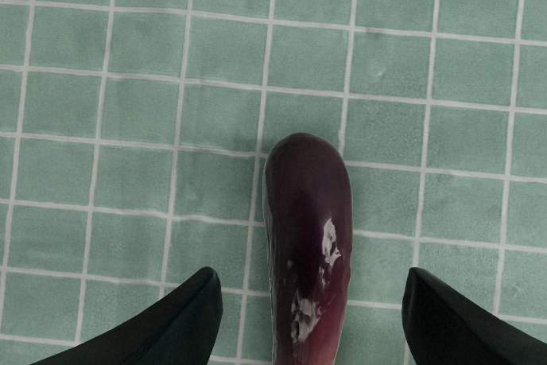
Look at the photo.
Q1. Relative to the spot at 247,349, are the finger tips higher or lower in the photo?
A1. In the photo, the finger tips appear higher than the spot at 247,349.

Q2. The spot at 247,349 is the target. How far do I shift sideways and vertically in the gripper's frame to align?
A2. Shift 3.8 cm to the left and 6.5 cm down.

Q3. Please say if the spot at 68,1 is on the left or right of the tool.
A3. Left, that's it.

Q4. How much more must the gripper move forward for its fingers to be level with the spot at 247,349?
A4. 3.4 cm from the fingertips.

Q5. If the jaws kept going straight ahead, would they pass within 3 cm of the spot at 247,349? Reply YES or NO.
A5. NO

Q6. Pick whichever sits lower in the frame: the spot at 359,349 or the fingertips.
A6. In the frame, the spot at 359,349 appears lower than the fingertips.

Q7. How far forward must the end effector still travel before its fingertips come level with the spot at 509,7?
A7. Roughly 11.6 cm.

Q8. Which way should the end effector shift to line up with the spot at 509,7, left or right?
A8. Looks like right.

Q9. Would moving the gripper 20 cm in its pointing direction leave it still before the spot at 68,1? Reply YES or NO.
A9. NO

